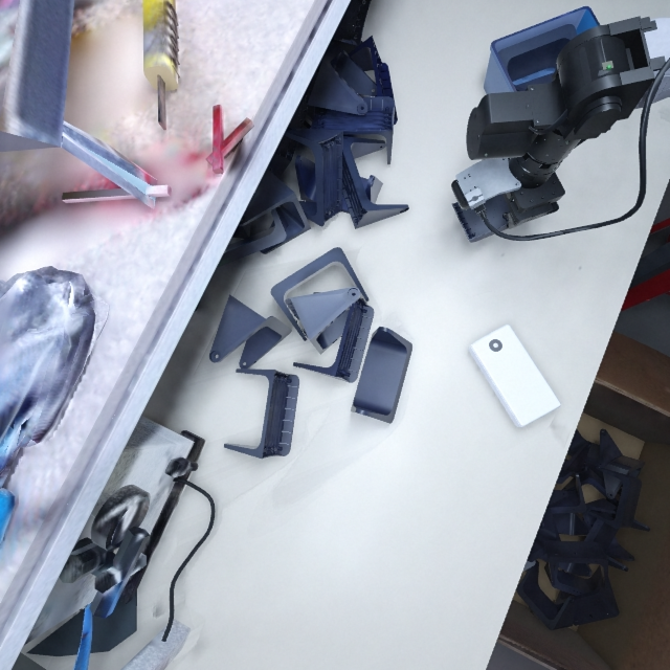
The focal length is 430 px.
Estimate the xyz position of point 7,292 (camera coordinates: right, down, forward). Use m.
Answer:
(-0.217, -0.028, 0.284)

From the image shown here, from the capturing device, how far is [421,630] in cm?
64.6

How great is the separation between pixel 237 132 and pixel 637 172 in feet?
2.427

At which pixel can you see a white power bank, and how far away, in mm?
[493, 360], 678 mm

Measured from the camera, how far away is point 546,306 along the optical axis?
0.712 meters

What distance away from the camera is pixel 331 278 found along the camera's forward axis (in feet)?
2.500

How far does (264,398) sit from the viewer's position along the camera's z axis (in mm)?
736

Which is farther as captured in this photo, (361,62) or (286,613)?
(361,62)

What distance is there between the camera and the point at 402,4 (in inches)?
33.41

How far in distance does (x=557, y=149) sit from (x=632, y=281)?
0.816 meters

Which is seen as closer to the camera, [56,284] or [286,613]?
[56,284]

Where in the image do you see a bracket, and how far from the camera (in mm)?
(331, 92), 695 mm

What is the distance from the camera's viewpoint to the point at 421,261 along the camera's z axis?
2.460ft

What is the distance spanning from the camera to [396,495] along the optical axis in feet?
2.245

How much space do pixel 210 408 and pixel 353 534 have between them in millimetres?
316

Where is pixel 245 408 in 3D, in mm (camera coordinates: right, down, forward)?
(-154, 127, 736)

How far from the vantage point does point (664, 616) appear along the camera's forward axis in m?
0.986

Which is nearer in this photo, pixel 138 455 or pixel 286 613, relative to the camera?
pixel 138 455

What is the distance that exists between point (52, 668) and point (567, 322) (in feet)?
3.320
